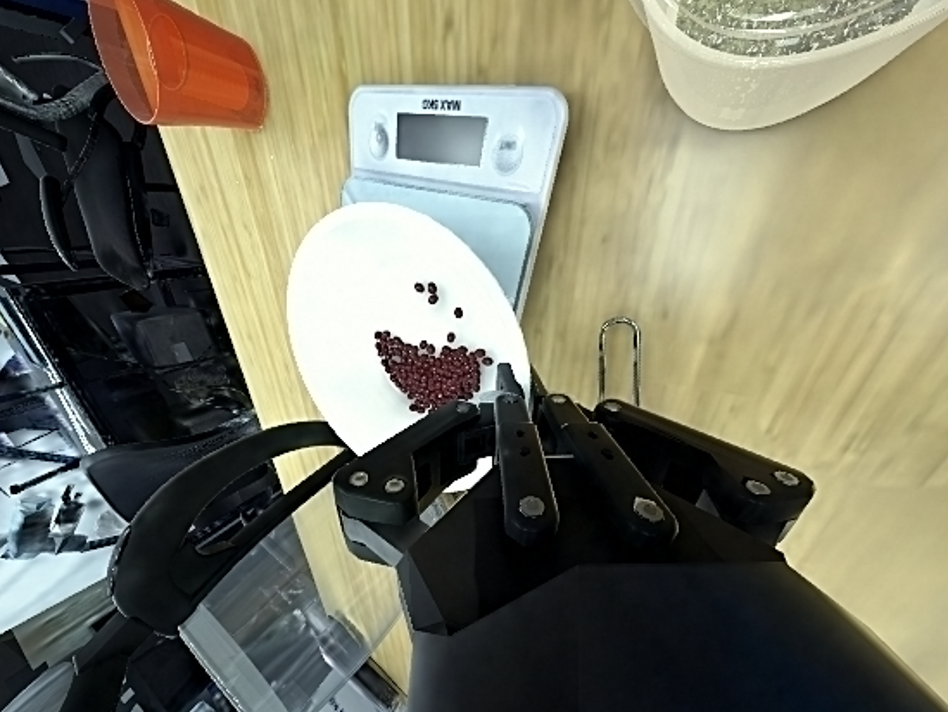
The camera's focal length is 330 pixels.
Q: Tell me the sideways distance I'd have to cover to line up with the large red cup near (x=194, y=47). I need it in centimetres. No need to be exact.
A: Looks like 21 centimetres left.
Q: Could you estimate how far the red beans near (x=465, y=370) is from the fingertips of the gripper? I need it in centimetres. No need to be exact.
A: Close to 4 centimetres.
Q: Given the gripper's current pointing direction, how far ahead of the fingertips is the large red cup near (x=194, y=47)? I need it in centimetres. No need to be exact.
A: Roughly 15 centimetres.
